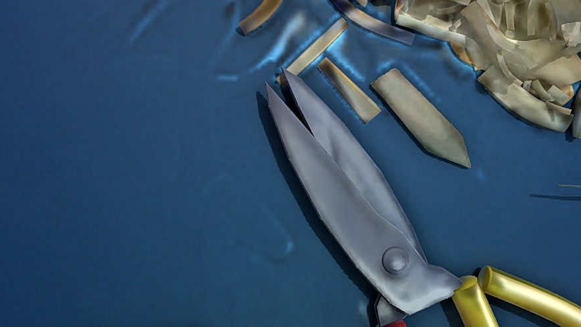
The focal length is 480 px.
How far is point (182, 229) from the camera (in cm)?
19.6
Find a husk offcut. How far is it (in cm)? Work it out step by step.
Location: (415, 117)
Edges: (379, 77), (470, 168)
Size in the image = √((470 − 379)² + (168 − 77)²) = 129 px
True size ≈ 5.3 cm
Distance = focal length × true size / size in the image = 480 × 5.3 / 129 = 19.7 cm
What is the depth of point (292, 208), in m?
0.197
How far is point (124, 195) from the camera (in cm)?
19.7
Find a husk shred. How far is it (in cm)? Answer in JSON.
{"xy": [391, 34], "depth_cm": 19.9}
